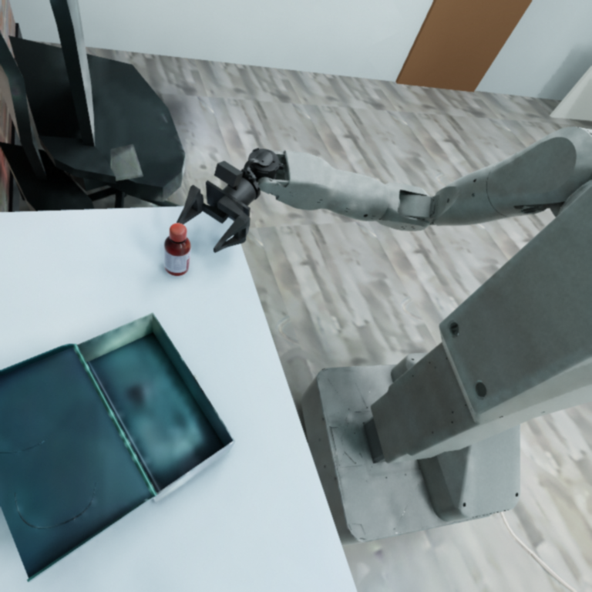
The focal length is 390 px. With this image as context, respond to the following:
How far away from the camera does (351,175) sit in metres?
0.901

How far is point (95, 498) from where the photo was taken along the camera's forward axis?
46.5 cm

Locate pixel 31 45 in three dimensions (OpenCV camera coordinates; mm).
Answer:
(-1067, -1014, 1583)

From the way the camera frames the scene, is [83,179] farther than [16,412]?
Yes

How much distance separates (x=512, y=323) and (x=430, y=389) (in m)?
0.330

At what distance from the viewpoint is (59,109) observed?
1.440 m

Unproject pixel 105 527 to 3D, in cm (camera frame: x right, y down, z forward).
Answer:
(-21.6, 26.2, 44.3)

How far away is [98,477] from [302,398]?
970 millimetres

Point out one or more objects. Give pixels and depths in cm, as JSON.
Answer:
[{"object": "dark green box", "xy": [58, 470], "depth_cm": 46.9}, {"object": "small red bottle", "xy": [175, 260], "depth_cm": 70.9}, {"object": "black office chair", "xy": [82, 131], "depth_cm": 112.7}]

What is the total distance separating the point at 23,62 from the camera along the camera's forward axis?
4.977 feet

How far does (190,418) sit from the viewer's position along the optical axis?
0.608 m

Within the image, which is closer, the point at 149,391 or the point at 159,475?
the point at 159,475

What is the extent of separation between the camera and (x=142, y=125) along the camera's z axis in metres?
1.513

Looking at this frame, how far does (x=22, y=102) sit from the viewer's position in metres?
0.958

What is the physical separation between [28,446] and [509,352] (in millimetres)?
681

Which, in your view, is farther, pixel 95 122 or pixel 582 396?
pixel 95 122

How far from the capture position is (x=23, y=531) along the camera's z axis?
0.428m
